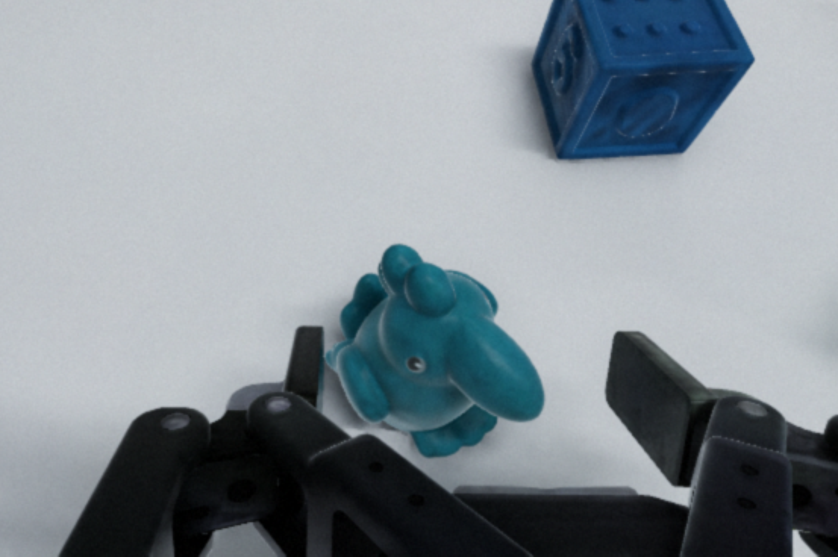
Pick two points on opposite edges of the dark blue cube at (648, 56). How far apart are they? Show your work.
Actual size ≈ 8.5 cm
Endpoints: (532, 62), (751, 51)
Apparent size = √((751 - 532)² + (62 - 51)²) = 219 px
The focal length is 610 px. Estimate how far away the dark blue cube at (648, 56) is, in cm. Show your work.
Depth = focal length × actual size / apparent size = 610 × 8.5 / 219 = 23.7 cm
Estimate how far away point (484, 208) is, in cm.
24.3
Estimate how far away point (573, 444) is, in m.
0.201
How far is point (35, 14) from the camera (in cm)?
29.2
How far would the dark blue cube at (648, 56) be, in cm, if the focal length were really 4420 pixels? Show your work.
Depth = focal length × actual size / apparent size = 4420 × 8.5 / 219 = 171.6 cm
